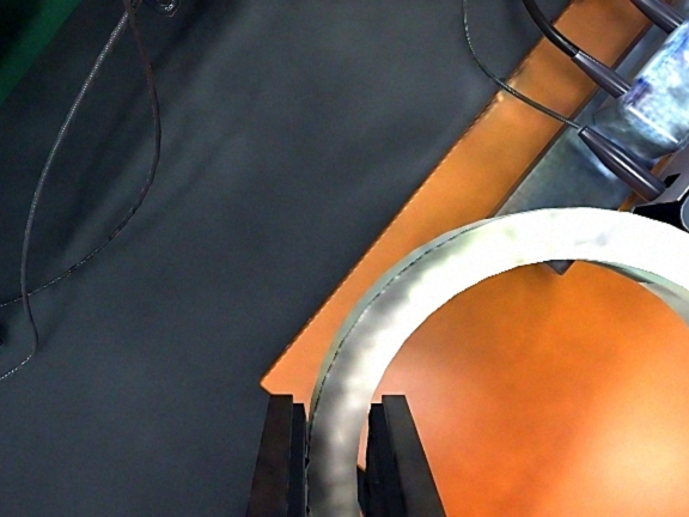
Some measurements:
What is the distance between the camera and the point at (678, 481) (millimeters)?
About 193 millimeters.
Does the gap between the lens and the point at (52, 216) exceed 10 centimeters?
Yes.
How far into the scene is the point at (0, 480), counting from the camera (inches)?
About 7.7 inches.
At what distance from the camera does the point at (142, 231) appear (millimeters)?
About 195 millimeters.
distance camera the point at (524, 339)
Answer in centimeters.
About 19.1 centimeters.
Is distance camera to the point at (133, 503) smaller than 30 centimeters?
Yes.
